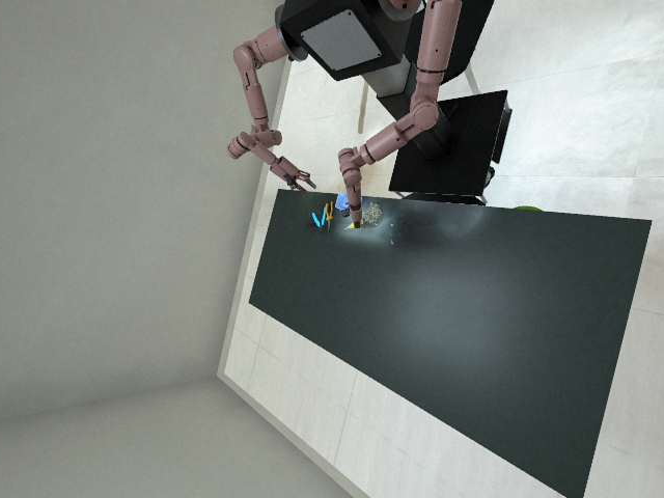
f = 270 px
Estimate, in the real 3D scene, the distance from the spot at (455,5) to the spot at (258,61). Answer in millimeters.
Answer: 789 millimeters
Work out how far the spot at (473,111) is from the spot at (409,66). Answer in millimeters.
Answer: 598 millimeters
Next, the distance between the spot at (465,137) and the spot at (406,135). Answer in millimeters.
Answer: 934 millimeters
